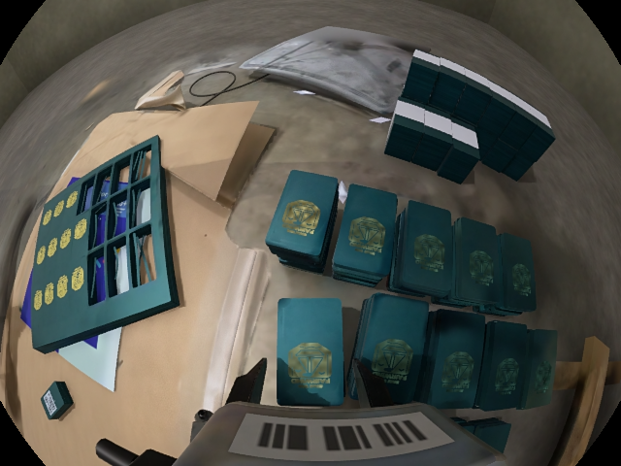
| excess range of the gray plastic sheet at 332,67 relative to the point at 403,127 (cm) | 14.9 |
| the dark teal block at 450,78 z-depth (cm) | 27.7 |
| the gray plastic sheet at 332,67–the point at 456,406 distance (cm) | 60.9 |
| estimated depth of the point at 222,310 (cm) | 25.9 |
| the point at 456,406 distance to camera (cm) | 14.3 |
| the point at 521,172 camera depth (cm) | 32.9 |
